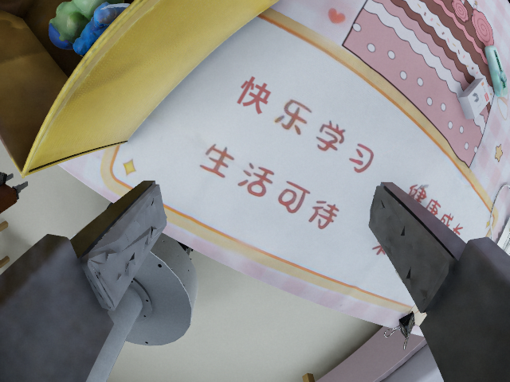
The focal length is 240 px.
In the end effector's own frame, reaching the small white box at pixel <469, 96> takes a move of 22 centimeters to the right, 6 centimeters up and 14 centimeters forward.
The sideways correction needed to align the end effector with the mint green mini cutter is 31 centimeters to the right.
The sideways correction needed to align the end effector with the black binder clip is 22 centimeters to the right.
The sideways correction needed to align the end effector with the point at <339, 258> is 8 centimeters to the right.
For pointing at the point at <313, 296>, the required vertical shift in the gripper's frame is down.
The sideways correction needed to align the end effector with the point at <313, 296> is 6 centimeters to the right.
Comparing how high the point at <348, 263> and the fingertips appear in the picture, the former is lower.
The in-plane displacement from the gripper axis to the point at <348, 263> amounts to 9 centimeters to the right and 13 centimeters down.
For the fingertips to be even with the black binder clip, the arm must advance 11 centimeters.
